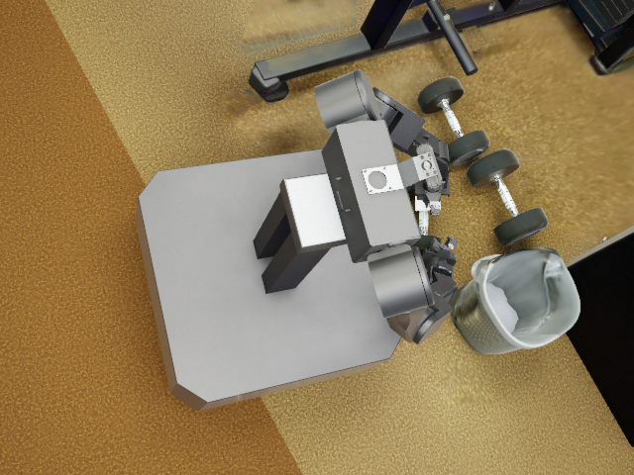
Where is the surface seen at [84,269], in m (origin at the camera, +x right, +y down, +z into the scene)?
(-0.641, 0.089, 2.019)

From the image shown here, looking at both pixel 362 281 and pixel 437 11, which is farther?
pixel 437 11

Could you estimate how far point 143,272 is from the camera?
81.01 inches

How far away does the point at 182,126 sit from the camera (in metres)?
2.232

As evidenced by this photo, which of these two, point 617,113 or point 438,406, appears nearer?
point 438,406

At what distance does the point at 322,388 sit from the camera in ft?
6.831

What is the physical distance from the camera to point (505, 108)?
2.568m

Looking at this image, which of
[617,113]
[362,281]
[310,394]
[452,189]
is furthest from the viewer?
[617,113]

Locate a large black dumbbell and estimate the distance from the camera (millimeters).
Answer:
(490, 168), 2292 millimeters

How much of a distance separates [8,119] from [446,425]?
1.545 m

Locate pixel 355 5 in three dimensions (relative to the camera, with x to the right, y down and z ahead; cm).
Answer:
(13.3, -80.8, 254.5)

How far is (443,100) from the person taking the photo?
7.866 ft

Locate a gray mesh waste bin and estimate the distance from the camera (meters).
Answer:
(541, 286), 2.155 meters

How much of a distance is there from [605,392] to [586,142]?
0.894 metres

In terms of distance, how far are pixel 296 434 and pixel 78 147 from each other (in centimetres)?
103.2

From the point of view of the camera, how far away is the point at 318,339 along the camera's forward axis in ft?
6.094

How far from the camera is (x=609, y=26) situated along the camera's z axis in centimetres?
265.6

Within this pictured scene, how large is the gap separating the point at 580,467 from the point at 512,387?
0.308 m

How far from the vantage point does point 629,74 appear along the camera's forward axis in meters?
2.769
